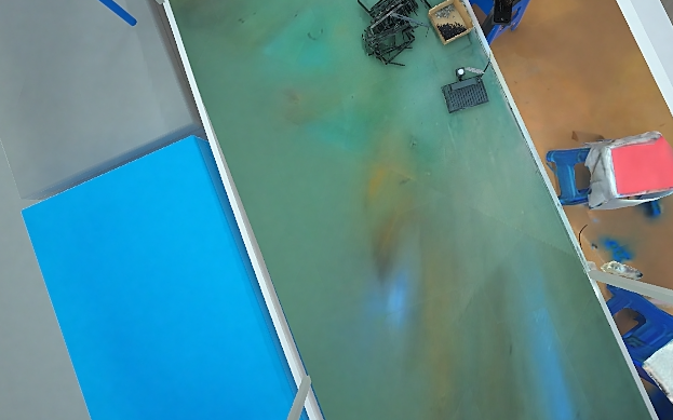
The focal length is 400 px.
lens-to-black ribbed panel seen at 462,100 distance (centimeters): 178
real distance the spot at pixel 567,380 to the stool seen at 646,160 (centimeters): 110
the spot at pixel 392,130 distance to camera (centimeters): 183
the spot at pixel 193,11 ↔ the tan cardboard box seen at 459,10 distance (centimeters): 126
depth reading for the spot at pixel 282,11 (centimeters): 187
